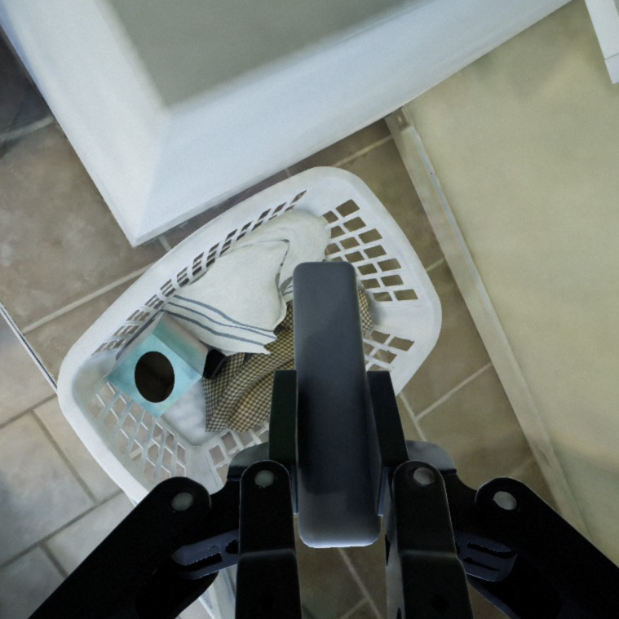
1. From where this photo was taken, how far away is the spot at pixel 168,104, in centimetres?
Roughly 18.3 centimetres.
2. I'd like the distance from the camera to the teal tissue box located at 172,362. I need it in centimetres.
It's about 82.3 centimetres away.
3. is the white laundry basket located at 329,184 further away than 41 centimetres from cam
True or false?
true
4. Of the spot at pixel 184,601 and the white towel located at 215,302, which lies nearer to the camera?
The spot at pixel 184,601, it seems.
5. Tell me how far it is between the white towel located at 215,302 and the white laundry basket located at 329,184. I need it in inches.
Approximately 11.5 inches.
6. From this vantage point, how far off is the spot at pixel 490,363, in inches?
49.0 inches or so.
